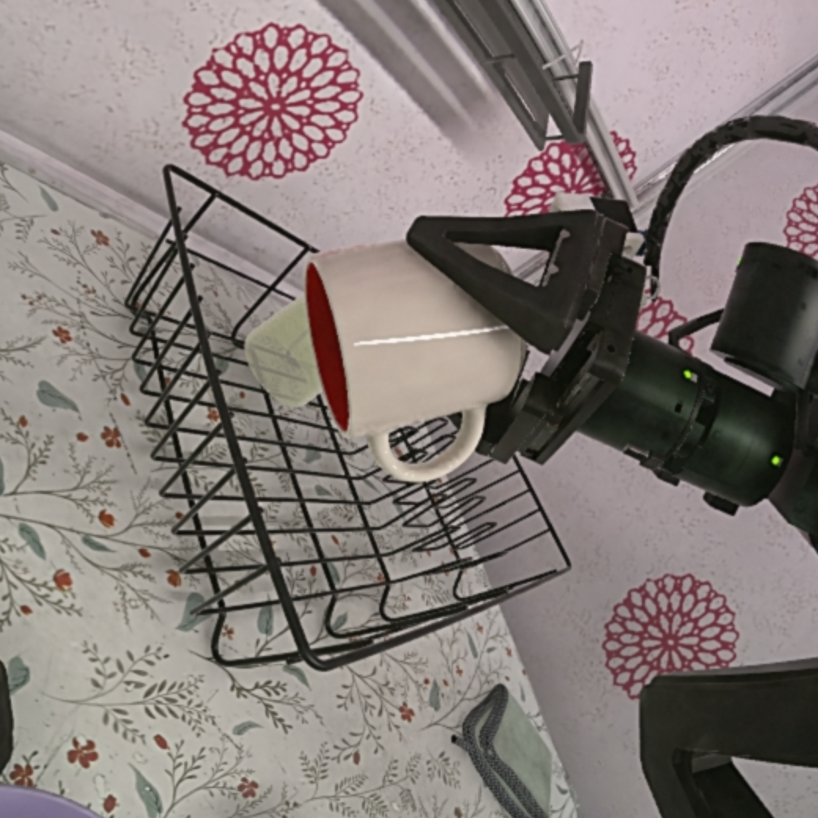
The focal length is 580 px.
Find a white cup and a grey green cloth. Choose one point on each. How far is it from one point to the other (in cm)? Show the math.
White cup: at (368, 315), depth ≈ 22.1 cm
Grey green cloth: at (523, 782), depth ≈ 42.2 cm
Offset across the image ≈ 43.9 cm
Depth offset = 42.2 − 22.1 = 20.1 cm
Distance = √(offset across the image² + depth offset²) = √(43.9² + 20.1²) = 48.3 cm
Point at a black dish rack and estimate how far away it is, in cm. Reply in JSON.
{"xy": [307, 653], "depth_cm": 21.5}
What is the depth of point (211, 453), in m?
0.422
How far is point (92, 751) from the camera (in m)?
0.212
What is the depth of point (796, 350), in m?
0.215
